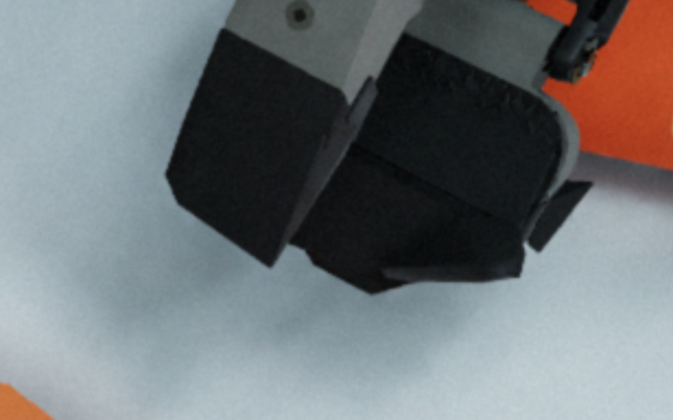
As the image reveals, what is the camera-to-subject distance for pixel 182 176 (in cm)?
22.5

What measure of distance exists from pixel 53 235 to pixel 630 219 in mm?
117

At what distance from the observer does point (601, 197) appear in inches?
12.82

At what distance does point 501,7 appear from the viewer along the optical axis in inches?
10.47

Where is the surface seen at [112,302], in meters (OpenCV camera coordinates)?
(-0.044, 0.018, 0.307)

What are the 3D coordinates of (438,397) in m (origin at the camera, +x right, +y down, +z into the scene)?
(0.019, 0.035, 0.299)

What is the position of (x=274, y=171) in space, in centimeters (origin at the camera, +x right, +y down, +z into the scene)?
(-0.9, -0.5, 21.8)

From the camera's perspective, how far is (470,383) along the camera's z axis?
11.83 inches

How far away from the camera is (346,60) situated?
21.3cm

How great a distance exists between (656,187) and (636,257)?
18 mm

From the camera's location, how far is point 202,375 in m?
0.30

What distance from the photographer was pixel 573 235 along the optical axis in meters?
0.32

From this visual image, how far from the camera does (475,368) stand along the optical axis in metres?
0.30

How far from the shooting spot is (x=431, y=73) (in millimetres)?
269

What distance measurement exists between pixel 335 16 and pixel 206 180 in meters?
0.03
